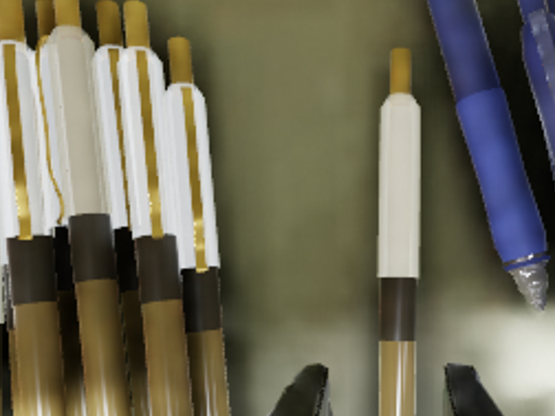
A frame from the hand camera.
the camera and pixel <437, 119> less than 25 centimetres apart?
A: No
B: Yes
B: Yes
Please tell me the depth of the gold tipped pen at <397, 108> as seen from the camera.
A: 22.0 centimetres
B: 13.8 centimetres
B: 13.8 centimetres
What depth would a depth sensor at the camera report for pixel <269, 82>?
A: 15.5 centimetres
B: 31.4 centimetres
A: 15.5 centimetres
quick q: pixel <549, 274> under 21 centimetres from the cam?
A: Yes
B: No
A: Yes
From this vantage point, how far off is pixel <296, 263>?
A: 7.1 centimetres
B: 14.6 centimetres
B: 14.6 centimetres
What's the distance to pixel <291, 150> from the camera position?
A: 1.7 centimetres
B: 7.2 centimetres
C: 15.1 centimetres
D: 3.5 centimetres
C: 15.1 centimetres
